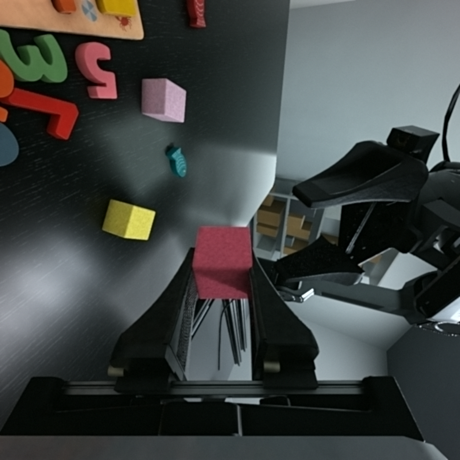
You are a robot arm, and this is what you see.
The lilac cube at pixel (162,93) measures 4.6 cm across.
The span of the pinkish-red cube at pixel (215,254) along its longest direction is 4.8 cm.
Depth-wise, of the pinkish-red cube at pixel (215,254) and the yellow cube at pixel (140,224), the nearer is the pinkish-red cube.
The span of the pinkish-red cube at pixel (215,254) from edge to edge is 3.4 cm.
